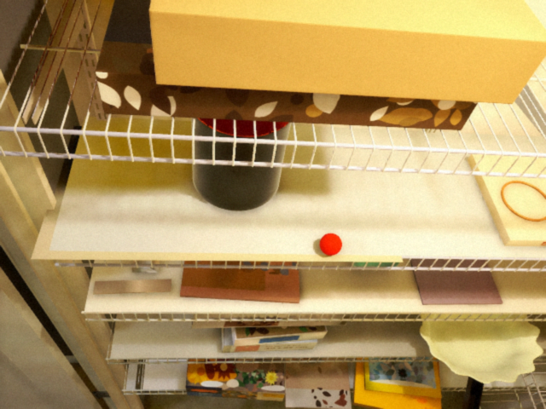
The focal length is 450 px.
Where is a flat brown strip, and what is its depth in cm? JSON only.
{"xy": [119, 287], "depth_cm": 97.7}
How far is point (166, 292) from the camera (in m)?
0.988
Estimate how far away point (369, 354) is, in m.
1.261
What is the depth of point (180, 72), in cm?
49.2
